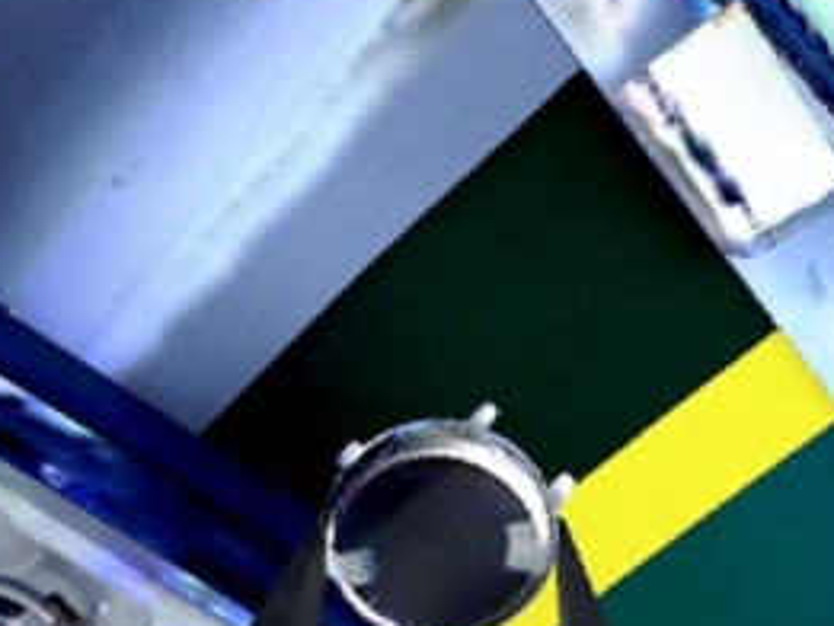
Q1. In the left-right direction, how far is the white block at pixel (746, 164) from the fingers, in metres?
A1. Right by 0.08 m.

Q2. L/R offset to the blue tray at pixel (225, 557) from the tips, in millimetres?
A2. Left by 61 mm.

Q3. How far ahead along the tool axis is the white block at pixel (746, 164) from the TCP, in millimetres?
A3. 80 mm.

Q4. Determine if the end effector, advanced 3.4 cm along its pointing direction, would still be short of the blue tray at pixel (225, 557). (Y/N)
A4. N.

